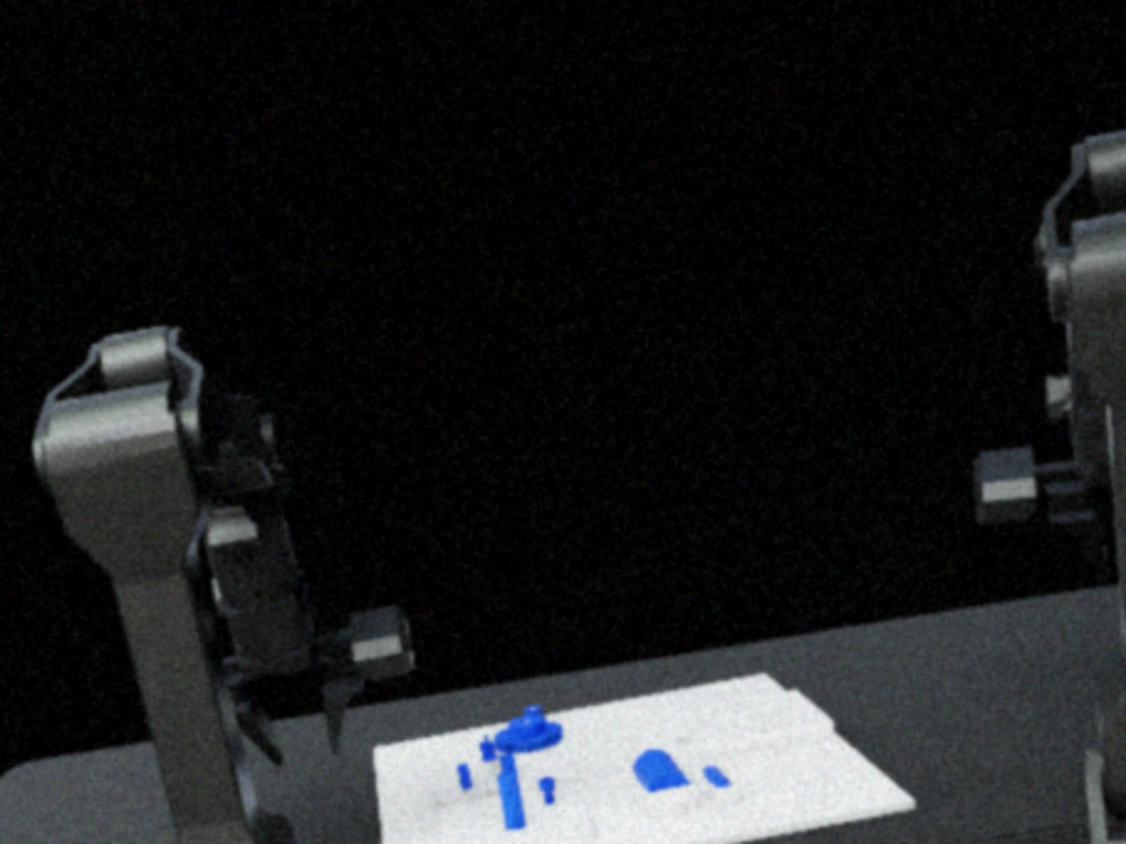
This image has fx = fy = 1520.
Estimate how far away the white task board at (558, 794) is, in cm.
123.9
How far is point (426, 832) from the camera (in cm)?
120.1
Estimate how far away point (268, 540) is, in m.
1.016
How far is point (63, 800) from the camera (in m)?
1.488
